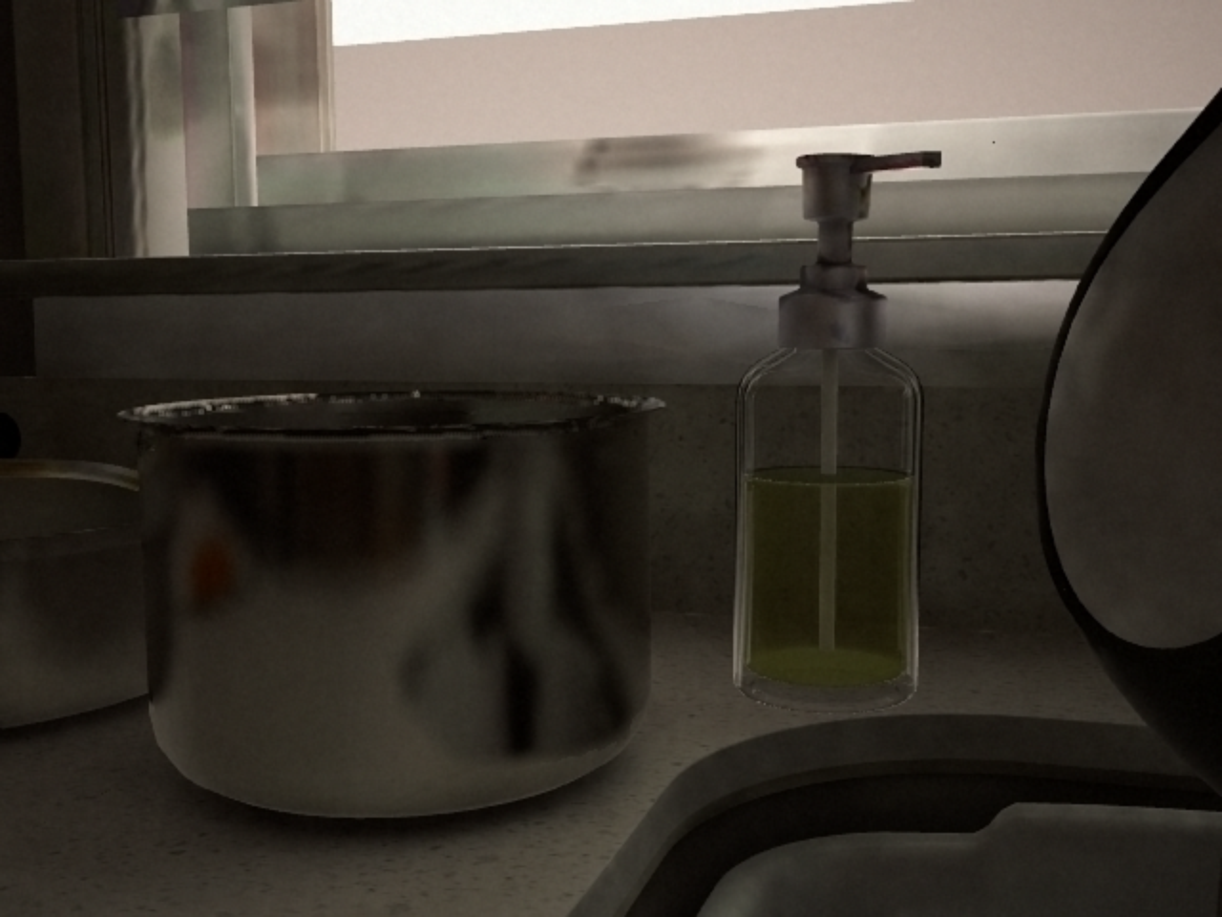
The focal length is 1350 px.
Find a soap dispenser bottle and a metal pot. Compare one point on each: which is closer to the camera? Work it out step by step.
Soap dispenser bottle: at (837, 575), depth ≈ 46.4 cm
Metal pot: at (382, 661), depth ≈ 35.7 cm
Compare the depths: 35.7 < 46.4
Answer: metal pot
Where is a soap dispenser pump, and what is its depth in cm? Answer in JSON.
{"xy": [820, 306], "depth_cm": 47.0}
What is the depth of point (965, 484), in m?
0.595
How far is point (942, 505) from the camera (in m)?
0.598
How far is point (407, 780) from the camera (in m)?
0.361
